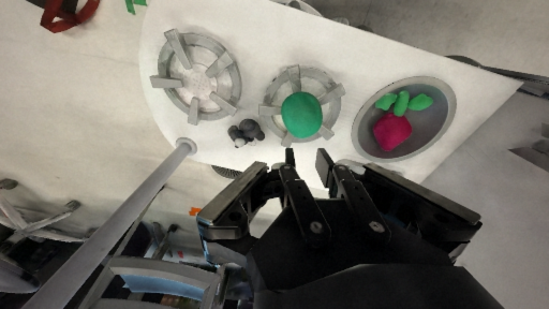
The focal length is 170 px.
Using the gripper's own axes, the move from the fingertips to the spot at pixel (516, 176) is 316 mm to the right, 59 mm down and 55 mm forward.
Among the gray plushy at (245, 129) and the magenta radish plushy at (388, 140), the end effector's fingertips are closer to the gray plushy.
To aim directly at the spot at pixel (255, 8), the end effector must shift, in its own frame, up.
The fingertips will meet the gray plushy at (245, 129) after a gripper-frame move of 80 mm to the left, 15 mm down and 135 mm forward.
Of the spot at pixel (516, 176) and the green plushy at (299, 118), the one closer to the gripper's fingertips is the green plushy at (299, 118).
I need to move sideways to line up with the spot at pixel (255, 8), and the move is 54 mm to the left.
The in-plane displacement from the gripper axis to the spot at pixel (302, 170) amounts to 34 mm to the right and 121 mm down.
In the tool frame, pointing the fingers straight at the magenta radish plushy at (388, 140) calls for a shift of 189 mm to the right and 43 mm down.
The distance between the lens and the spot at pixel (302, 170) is 383 mm.
